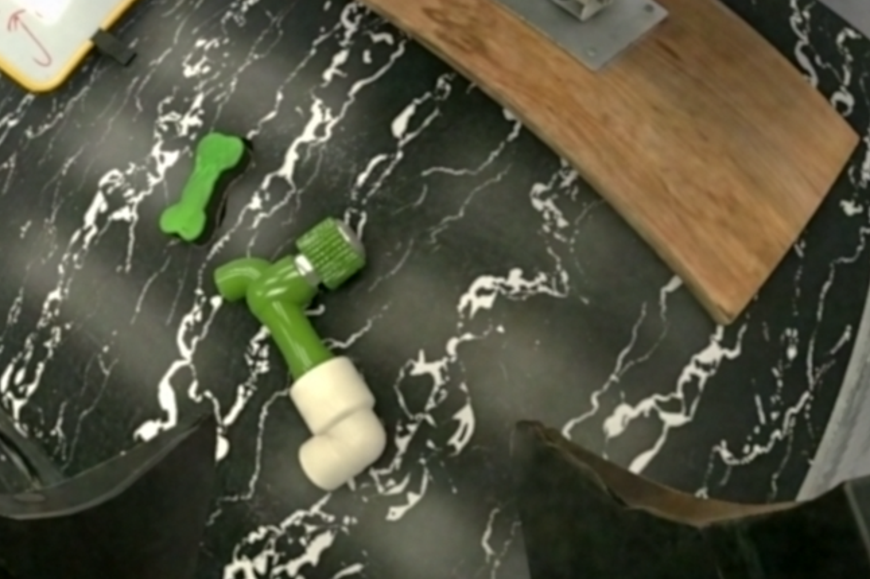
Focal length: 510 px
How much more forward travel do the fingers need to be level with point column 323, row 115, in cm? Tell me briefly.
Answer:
25.1 centimetres in the pointing direction.
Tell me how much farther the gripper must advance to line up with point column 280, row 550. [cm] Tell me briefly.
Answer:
Looks like 1.6 centimetres.
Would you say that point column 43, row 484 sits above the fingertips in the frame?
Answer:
No.
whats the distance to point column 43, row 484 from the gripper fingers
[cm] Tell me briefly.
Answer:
Estimated at 33.4 centimetres.
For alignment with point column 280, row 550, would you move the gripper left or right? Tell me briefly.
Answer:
I'm going with left.
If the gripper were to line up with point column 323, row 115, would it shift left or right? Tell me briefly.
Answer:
Pretty sure it's left.
